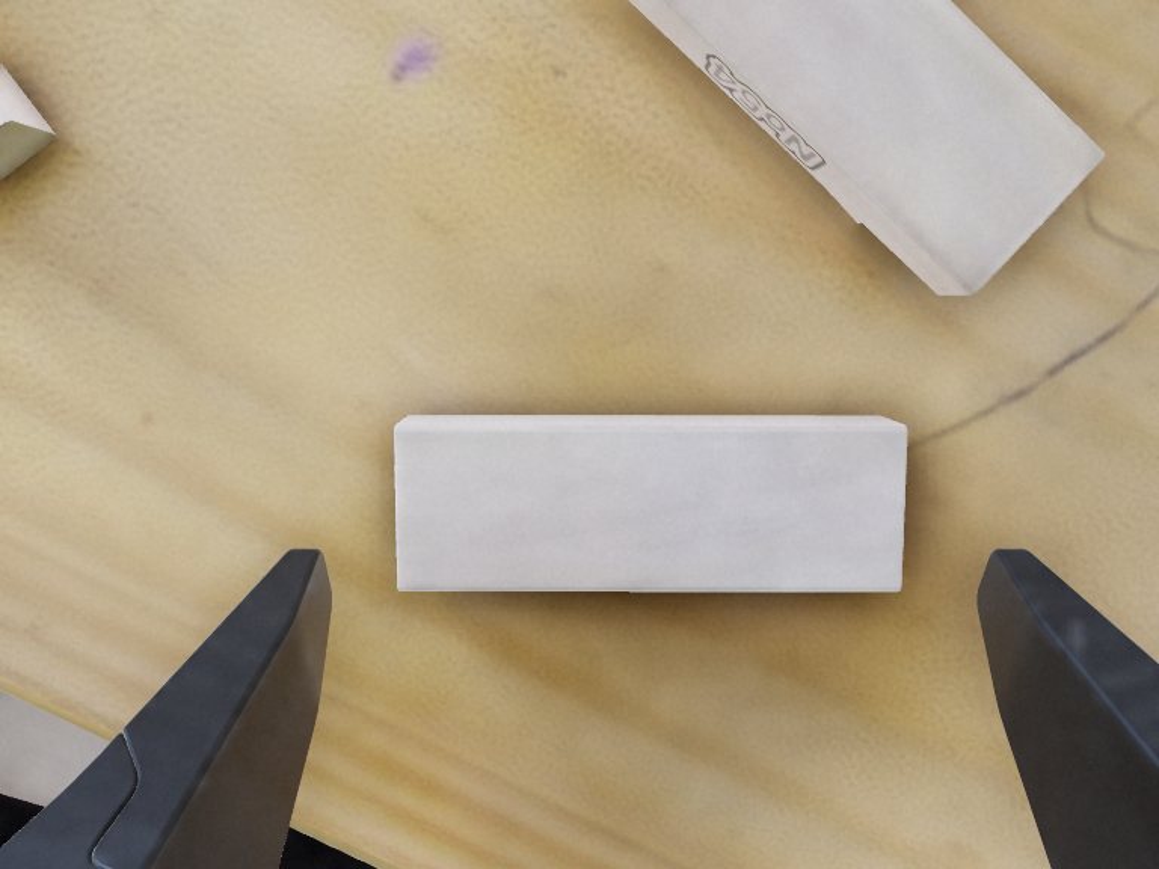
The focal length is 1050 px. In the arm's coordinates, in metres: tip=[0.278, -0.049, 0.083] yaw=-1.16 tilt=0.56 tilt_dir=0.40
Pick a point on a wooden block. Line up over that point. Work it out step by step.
Wooden block: pixel (714, 495)
Going straight down, the gripper lands at: (646, 545)
Error right in the image ≈ 0.010 m
Error up in the image ≈ 0.008 m
Image right, in the arm's axes = (cos(yaw), sin(yaw)) = (cos(-1.16), sin(-1.16)) = (0.399, -0.917)
Image up, in the arm's axes = (-sin(yaw), cos(yaw)) = (0.917, 0.399)
Move = error right · image right + error up · image up = 0.010 · (0.399, -0.917) + 0.008 · (0.917, 0.399) = (0.011, -0.006) m
New position = tip + move = (0.278, -0.049) + (0.011, -0.006) = (0.289, -0.055) m
Length of the move = √(0.011² + (-0.006)²) = 0.013 m
Lined up to begin with (within 0.02 m)? 0.013 < 0.02, so yes
